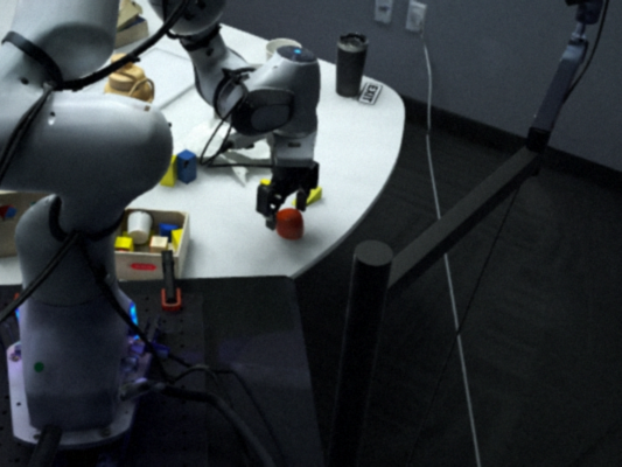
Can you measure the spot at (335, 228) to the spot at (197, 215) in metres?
0.3
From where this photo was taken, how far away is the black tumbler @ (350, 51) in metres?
2.0
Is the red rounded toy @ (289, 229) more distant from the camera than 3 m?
no
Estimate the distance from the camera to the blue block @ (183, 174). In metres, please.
1.7
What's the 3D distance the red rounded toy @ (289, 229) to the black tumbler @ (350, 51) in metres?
0.6
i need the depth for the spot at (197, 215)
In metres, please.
1.7
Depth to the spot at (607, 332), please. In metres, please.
2.5
